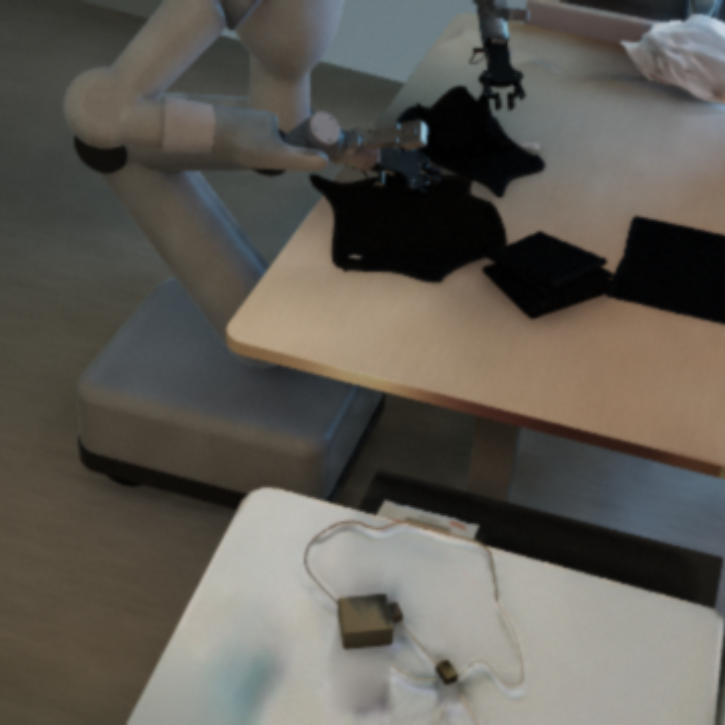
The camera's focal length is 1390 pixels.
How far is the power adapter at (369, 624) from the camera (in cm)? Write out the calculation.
Actual size ≈ 6.7 cm
Endpoints: (367, 596), (372, 646)
Size in pixels = sqrt((372 - 367)^2 + (646 - 596)^2) = 50 px
Distance from the camera = focal length * actual size / size in pixels = 1390 * 6.7 / 50 = 186.3 cm
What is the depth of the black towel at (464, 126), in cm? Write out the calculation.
Actual size ≈ 14.8 cm
Endpoints: (445, 93), (482, 156)
Size in pixels = sqrt((482 - 445)^2 + (156 - 93)^2) = 73 px
Distance from the camera = focal length * actual size / size in pixels = 1390 * 14.8 / 73 = 281.8 cm
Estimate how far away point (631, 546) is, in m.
2.203
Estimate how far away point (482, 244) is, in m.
2.607
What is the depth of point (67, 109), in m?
2.202
